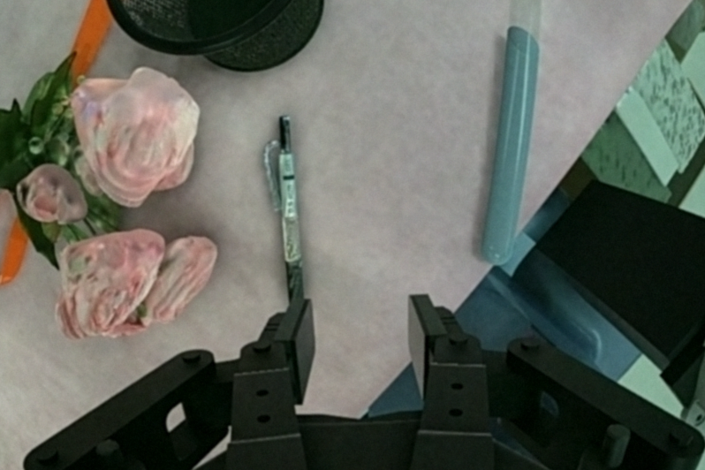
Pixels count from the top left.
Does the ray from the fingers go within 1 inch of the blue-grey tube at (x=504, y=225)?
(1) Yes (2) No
2
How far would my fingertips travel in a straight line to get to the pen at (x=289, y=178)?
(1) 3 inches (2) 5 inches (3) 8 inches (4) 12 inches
2
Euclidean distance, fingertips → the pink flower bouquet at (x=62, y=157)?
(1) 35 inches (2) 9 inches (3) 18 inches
2
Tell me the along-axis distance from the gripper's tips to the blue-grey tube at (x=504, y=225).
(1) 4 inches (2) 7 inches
1
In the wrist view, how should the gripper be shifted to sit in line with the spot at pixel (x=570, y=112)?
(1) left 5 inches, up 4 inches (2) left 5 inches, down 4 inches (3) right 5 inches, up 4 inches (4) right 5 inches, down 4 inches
3
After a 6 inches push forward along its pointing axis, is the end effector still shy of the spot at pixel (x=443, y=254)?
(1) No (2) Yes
1
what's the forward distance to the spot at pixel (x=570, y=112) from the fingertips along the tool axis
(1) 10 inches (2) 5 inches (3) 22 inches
2
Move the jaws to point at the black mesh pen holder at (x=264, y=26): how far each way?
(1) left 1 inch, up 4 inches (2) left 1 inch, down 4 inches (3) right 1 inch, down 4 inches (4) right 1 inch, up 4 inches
1
